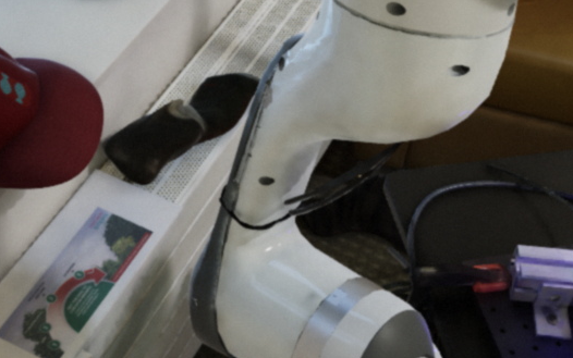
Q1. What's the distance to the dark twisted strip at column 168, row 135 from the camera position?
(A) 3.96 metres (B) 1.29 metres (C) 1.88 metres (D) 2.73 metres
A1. (B) 1.29 metres

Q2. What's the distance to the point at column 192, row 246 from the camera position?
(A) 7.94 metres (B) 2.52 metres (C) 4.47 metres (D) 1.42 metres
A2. (D) 1.42 metres

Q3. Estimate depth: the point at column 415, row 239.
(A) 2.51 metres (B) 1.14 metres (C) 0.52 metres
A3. (B) 1.14 metres

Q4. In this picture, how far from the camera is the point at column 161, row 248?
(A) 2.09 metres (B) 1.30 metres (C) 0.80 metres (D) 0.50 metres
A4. (B) 1.30 metres

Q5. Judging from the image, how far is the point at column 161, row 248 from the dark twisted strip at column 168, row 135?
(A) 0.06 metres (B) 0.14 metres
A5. (B) 0.14 metres

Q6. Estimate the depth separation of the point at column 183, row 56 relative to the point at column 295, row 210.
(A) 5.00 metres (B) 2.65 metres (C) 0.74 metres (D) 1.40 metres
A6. (C) 0.74 metres

